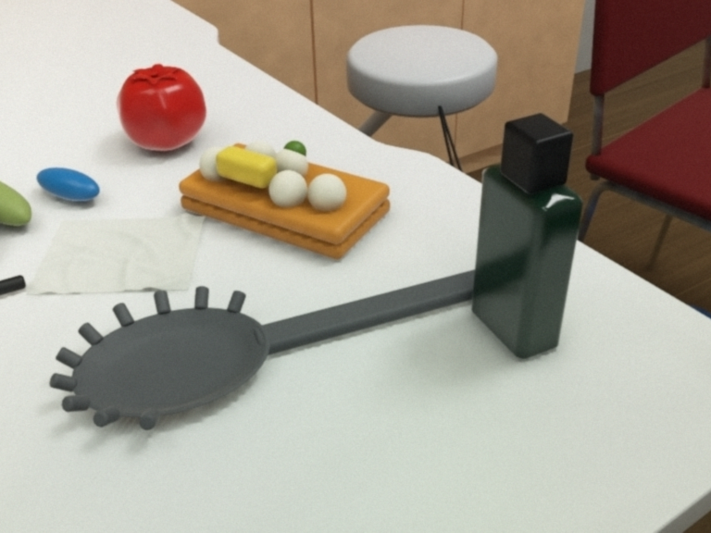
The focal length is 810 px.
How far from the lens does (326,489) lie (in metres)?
0.450

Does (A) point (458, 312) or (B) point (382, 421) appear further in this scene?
(A) point (458, 312)

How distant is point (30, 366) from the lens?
1.752 ft

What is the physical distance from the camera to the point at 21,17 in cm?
109.5

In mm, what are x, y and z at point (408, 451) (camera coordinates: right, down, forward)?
(31, 107, 471)

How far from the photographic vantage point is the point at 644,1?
1.279m

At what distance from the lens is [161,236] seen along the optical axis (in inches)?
25.75

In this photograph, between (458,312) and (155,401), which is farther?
(458,312)

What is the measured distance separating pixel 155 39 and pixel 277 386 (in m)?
0.650

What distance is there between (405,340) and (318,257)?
0.116 m

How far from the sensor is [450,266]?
616 millimetres

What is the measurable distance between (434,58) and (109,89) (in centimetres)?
47.2

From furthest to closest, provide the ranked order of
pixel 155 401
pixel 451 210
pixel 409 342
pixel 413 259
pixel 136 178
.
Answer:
pixel 136 178
pixel 451 210
pixel 413 259
pixel 409 342
pixel 155 401

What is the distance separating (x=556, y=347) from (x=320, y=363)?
15.7 centimetres

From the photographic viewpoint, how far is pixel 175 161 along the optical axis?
2.484 ft

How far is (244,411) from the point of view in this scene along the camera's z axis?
1.635 ft

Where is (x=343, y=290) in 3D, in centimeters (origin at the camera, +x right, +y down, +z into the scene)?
(-0.9, 1.7, 59.4)
